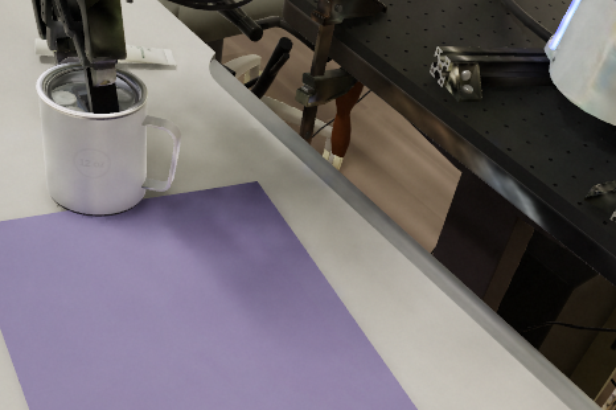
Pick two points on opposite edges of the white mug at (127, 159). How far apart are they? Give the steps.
Real span ~ 10.7 cm
Opposite edges: (43, 154), (176, 162)
Apparent span = sqrt((176 - 43)**2 + (162 - 154)**2) = 133 px
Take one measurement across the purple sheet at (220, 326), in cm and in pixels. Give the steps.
Real span ~ 26.1 cm
Opposite edges: (26, 401), (330, 284)
Apparent span = sqrt((330 - 26)**2 + (401 - 284)**2) = 326 px
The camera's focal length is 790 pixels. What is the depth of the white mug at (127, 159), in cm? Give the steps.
Distance from the camera = focal length * real span / apparent span = 790 * 10.7 / 133 = 63.6 cm
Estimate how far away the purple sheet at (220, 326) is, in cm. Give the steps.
Distance from the camera = focal length * real span / apparent span = 790 * 26.1 / 326 = 63.2 cm
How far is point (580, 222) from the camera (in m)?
0.713
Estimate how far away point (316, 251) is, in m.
0.730
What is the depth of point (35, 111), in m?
0.773
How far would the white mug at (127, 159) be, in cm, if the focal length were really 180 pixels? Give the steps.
Distance from the camera = focal length * real span / apparent span = 180 * 10.7 / 133 = 14.5 cm
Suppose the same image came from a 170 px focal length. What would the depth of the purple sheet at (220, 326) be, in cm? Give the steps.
Distance from the camera = focal length * real span / apparent span = 170 * 26.1 / 326 = 13.6 cm
